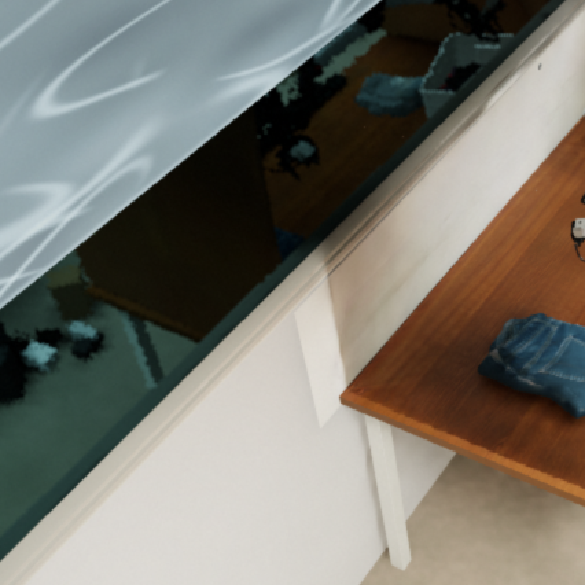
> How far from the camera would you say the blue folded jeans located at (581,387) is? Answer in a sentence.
Along the camera's viewing axis, the blue folded jeans located at (581,387) are 2.2 meters out.
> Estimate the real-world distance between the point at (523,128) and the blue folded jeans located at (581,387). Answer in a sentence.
The real-world distance between the point at (523,128) and the blue folded jeans located at (581,387) is approximately 0.9 meters.
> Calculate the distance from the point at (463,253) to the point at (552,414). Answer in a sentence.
The distance from the point at (463,253) to the point at (552,414) is 0.6 meters.
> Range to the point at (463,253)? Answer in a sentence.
Looking through the camera, the point at (463,253) is about 2.7 meters away.
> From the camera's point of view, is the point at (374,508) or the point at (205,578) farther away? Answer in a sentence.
Of the point at (205,578) and the point at (374,508), the one with the larger depth is the point at (374,508).
